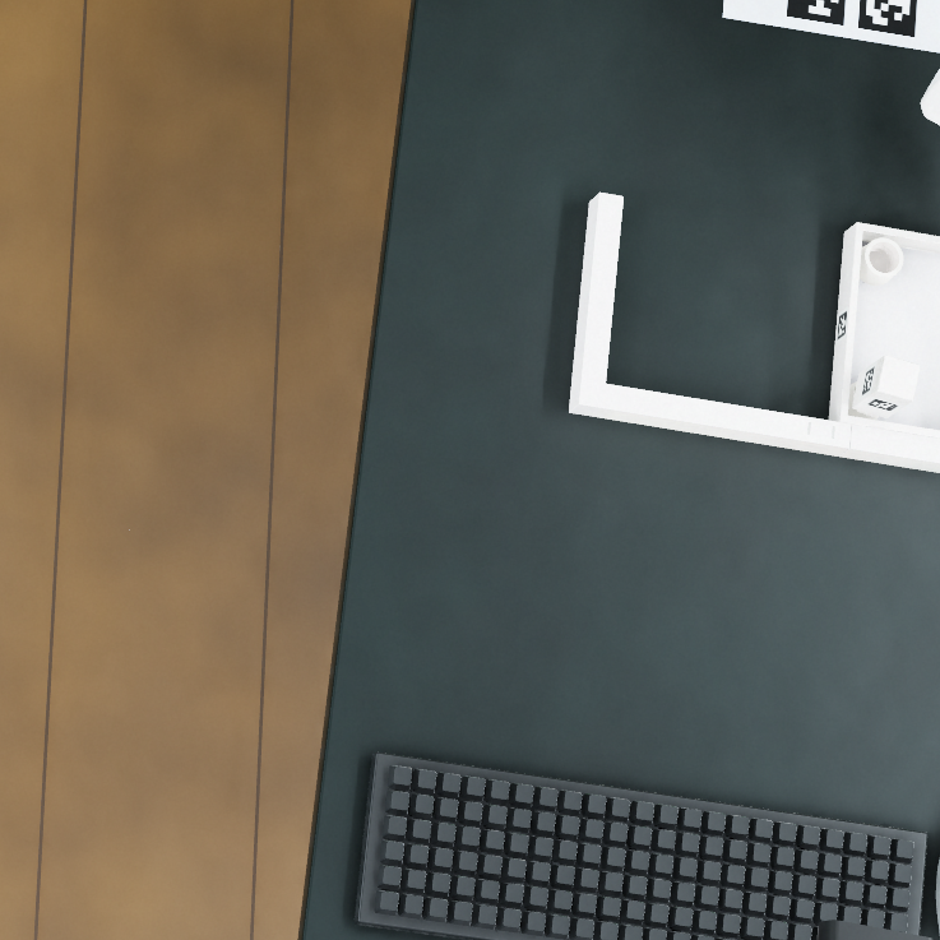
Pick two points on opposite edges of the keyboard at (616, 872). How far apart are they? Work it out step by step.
True span ~ 43.9 cm
Edge pixels: (363, 837), (920, 915)
Span in pixels = sqrt((920 - 363)**2 + (915 - 837)**2) = 562 px
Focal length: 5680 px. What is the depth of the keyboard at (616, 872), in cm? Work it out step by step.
Distance from the camera = focal length * true span / span in pixels = 5680 * 43.9 / 562 = 443.7 cm
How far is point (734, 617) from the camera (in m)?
4.39
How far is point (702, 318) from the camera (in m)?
4.44
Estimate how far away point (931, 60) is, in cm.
455.0
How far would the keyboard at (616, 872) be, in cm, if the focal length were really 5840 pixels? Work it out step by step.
Distance from the camera = focal length * true span / span in pixels = 5840 * 43.9 / 562 = 456.2 cm
